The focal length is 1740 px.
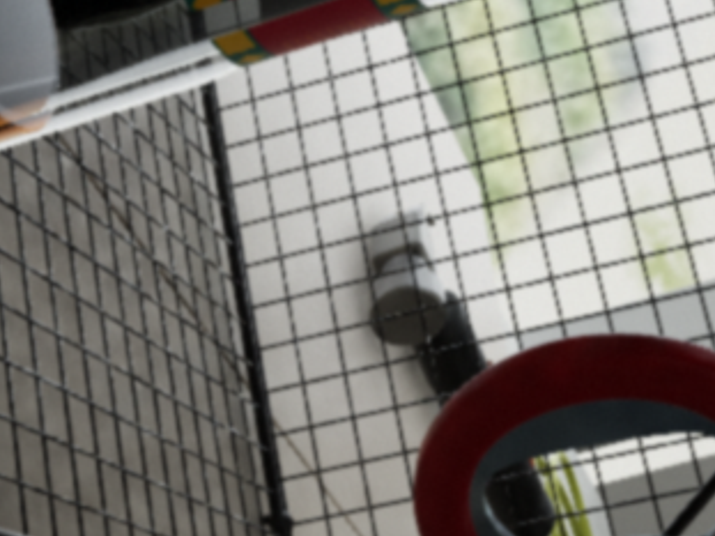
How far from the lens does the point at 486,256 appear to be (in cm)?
102.1

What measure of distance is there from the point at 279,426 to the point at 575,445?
342mm

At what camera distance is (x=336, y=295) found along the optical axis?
65.2 centimetres

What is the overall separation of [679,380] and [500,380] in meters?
0.02

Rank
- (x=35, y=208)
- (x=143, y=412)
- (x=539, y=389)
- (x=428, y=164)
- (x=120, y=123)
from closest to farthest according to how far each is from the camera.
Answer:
1. (x=539, y=389)
2. (x=35, y=208)
3. (x=143, y=412)
4. (x=120, y=123)
5. (x=428, y=164)

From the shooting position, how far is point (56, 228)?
41.2cm

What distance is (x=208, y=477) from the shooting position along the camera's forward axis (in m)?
0.46

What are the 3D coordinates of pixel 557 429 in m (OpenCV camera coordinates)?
(0.023, 0.018, 0.198)

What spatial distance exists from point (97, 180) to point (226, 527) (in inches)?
3.87

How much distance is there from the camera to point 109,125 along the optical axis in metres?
0.47

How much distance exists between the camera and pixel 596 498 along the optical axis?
1331 mm

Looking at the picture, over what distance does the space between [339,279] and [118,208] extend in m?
0.21

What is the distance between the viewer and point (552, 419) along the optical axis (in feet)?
0.65

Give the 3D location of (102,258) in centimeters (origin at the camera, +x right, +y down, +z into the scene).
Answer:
(-6.4, -0.2, 43.4)

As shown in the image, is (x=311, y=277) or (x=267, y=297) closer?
(x=267, y=297)

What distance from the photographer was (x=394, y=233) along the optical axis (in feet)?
2.36

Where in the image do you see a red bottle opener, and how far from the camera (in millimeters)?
(525, 415), 195 millimeters
